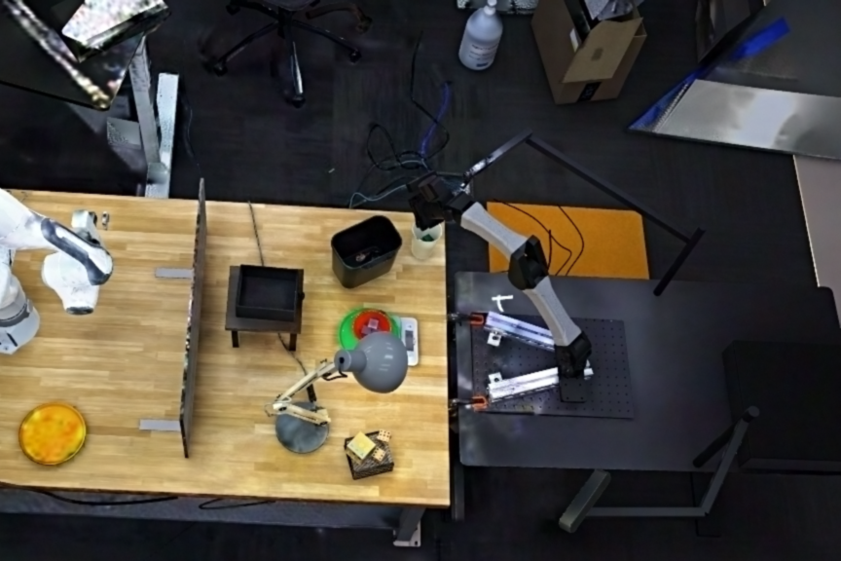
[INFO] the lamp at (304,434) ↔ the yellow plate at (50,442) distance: 0.68 m
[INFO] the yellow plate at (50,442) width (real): 0.18 m
